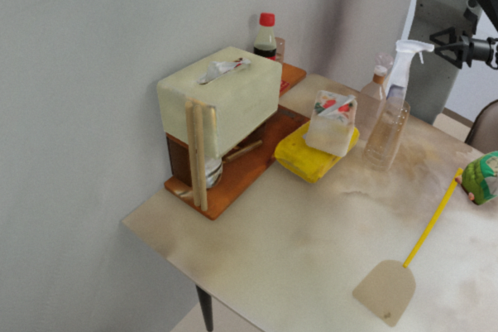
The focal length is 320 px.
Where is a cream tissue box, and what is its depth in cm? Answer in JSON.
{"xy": [246, 98], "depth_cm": 49.8}
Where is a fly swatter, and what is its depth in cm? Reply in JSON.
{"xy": [395, 277], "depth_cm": 51.2}
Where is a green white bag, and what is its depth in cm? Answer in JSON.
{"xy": [494, 176], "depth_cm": 56.6}
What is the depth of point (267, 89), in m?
0.543
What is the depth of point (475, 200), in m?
0.634
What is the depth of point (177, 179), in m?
0.659
